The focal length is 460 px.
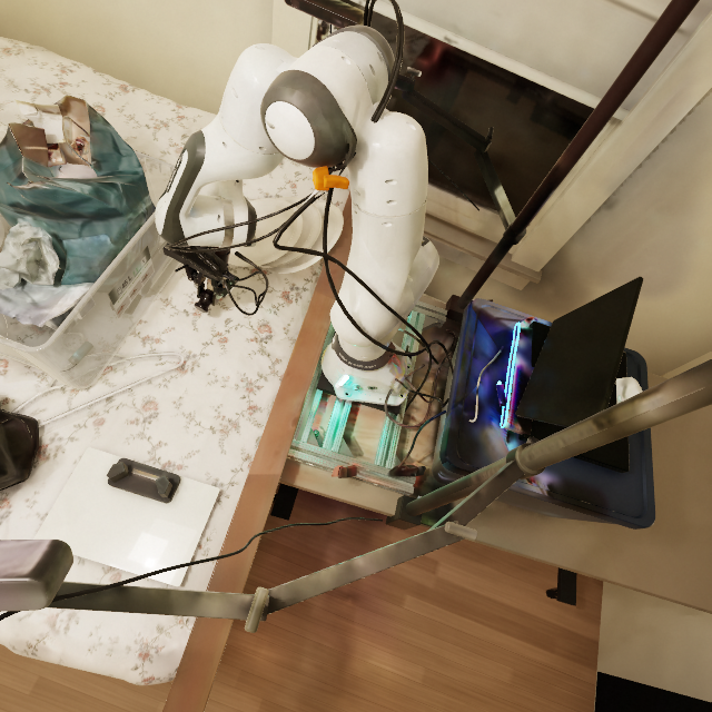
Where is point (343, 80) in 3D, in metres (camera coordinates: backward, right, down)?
(-0.530, -0.015, -0.318)

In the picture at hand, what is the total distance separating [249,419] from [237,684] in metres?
1.027

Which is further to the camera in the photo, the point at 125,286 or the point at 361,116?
the point at 125,286

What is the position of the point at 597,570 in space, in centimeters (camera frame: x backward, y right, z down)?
(-106.6, 56.2, 49.8)

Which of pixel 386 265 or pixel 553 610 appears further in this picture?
pixel 553 610

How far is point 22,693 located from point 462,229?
83.76 inches

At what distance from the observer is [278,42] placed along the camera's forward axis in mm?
1371

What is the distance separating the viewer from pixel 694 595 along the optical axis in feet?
3.565

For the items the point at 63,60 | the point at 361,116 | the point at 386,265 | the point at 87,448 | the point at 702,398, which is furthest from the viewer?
the point at 63,60

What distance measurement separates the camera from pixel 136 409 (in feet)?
3.466

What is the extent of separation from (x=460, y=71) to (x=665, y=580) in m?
1.449

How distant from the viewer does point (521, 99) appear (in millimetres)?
1345

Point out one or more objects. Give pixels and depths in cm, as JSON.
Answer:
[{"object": "white flat board", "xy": [95, 520], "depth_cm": 93.3}]

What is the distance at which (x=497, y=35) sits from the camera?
118.5 centimetres

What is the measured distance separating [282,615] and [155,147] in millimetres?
1603

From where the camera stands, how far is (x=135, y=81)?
168.7 centimetres

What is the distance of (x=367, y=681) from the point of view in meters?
1.589

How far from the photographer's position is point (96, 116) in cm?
103.2
